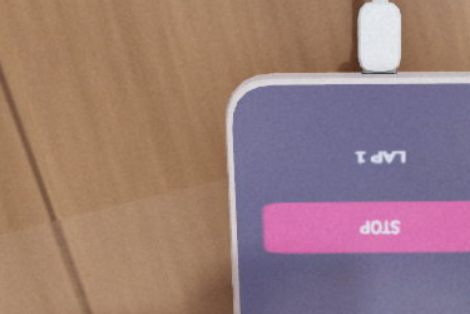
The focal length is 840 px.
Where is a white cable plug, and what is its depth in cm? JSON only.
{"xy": [386, 48], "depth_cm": 20.2}
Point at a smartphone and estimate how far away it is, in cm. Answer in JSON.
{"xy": [380, 215], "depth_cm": 21.0}
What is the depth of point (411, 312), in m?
0.216
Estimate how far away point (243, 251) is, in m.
0.212
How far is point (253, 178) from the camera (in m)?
0.207
